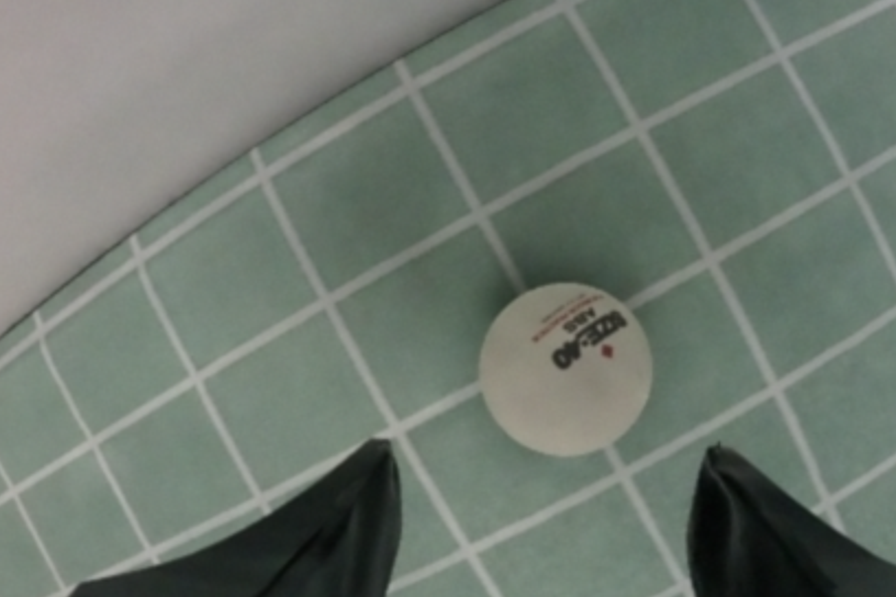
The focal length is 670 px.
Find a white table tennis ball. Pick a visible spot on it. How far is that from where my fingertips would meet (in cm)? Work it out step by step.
Where the fingertips would meet: pixel (555, 484), depth ~ 11.7 cm
White table tennis ball: pixel (585, 378), depth ~ 13.6 cm
Forward = object depth - fingertip depth = 13.6 - 11.7 = 1.9 cm
Right of the fingertips ~ 0.7 cm
Down from the fingertips ~ -1.7 cm
Distance = sqrt(forward**2 + right**2 + down**2) = sqrt(1.9**2 + 0.7**2 + (-1.7)**2) = 2.6 cm
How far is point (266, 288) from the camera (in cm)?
17.8
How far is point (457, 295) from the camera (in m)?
0.18
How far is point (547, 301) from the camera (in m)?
0.14
